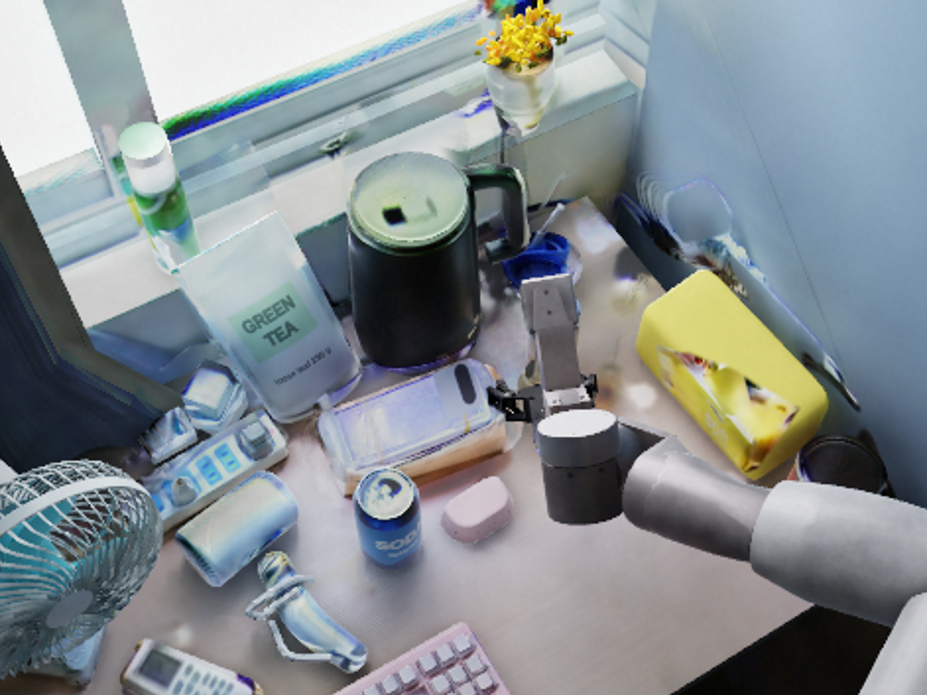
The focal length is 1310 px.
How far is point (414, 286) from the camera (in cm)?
132.9
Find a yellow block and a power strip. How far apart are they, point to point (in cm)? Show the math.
Yellow block: at (713, 379), depth ~ 136.5 cm
Power strip: at (241, 459), depth ~ 138.6 cm
Gap across the image ~ 50.4 cm
Depth gap = 138.6 - 136.5 = 2.1 cm
Distance = sqrt(gap across the image**2 + depth gap**2) = sqrt(50.4**2 + 2.1**2) = 50.4 cm
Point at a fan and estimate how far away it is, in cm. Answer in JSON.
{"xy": [58, 603], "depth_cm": 107.4}
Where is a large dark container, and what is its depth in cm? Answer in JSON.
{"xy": [441, 282], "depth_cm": 133.6}
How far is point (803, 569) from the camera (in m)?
0.934
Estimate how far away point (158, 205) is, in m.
1.252
